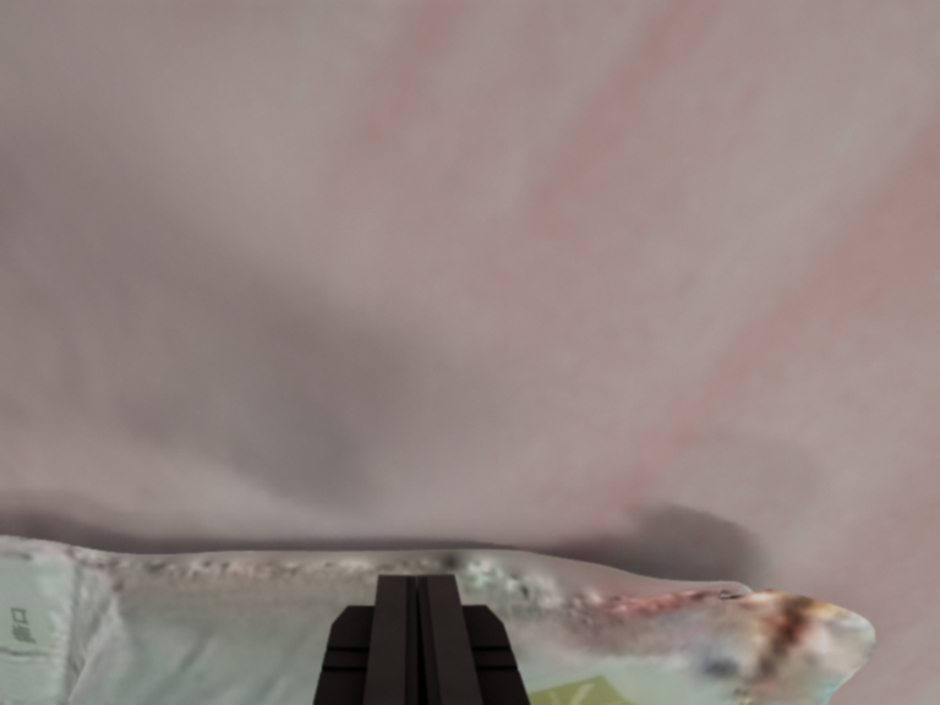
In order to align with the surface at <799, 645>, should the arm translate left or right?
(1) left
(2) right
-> (2)
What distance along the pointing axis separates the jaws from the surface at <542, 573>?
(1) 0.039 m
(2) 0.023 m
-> (1)
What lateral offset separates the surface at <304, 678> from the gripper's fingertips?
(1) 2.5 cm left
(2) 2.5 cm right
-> (1)
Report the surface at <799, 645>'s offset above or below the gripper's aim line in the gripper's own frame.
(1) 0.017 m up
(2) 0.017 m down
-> (2)
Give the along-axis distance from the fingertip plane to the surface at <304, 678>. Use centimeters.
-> 2.6 cm
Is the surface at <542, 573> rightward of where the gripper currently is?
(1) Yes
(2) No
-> (1)
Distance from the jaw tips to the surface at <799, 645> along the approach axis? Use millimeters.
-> 24 mm
